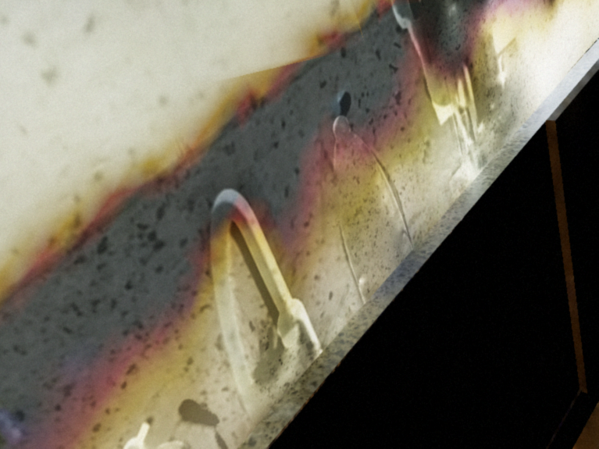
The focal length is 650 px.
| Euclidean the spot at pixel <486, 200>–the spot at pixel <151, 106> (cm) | 62.5 |
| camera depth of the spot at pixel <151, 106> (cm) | 58.1 |
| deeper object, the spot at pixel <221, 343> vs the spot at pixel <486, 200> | spot at pixel <486, 200> |
